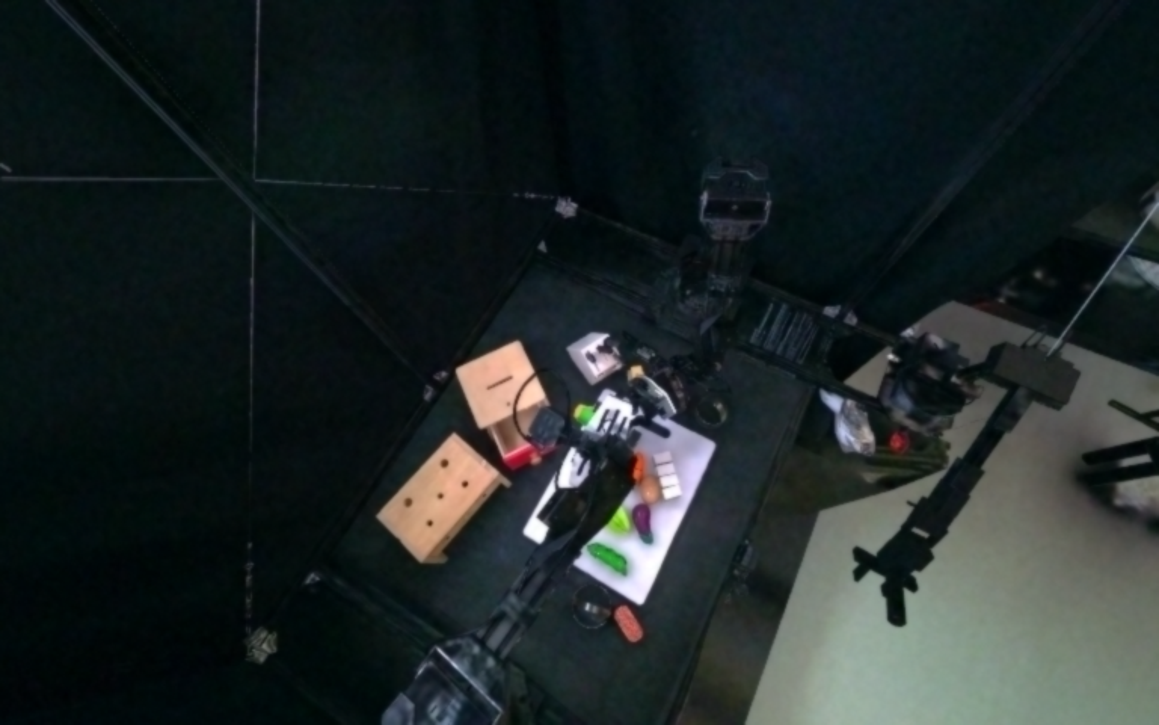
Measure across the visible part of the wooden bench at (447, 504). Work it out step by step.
True size ≈ 13.7 cm
Edge pixels: (414, 474), (466, 522)
Size in pixels = √((466 − 414)² + (522 − 474)²) = 71 px
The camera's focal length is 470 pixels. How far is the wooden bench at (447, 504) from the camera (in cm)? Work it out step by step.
Distance from the camera = focal length × true size / size in pixels = 470 × 13.7 / 71 = 90.7 cm
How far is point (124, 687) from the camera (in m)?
0.67
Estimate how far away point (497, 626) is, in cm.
52.8
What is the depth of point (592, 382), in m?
1.08
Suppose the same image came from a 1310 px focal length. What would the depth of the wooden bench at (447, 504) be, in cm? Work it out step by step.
Distance from the camera = focal length × true size / size in pixels = 1310 × 13.7 / 71 = 252.8 cm
